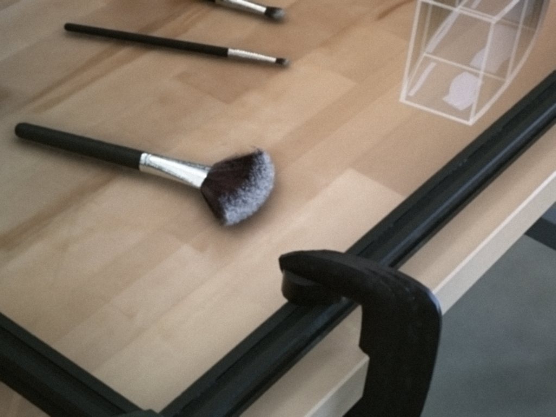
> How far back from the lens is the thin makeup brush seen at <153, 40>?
82.6 centimeters
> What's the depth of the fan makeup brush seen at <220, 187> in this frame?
70.0 centimeters
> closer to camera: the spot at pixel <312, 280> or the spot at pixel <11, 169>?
the spot at pixel <312, 280>
